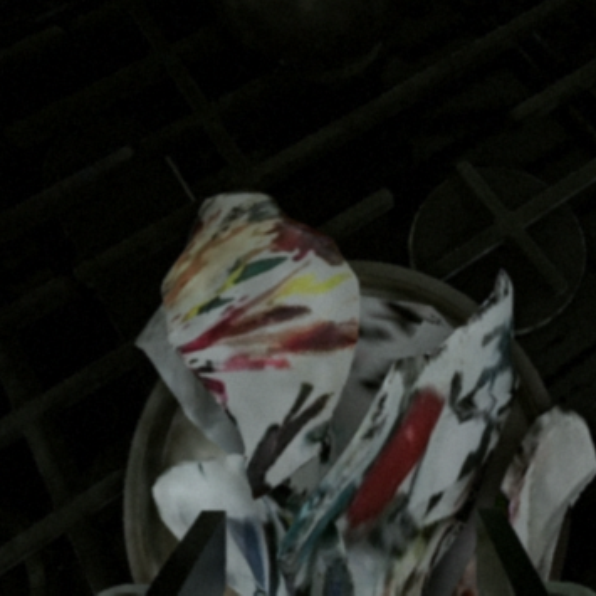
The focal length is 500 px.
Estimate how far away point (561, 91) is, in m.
0.293
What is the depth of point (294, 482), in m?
0.184
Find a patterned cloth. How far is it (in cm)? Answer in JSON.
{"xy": [430, 430], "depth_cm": 16.4}
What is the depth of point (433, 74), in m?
0.298
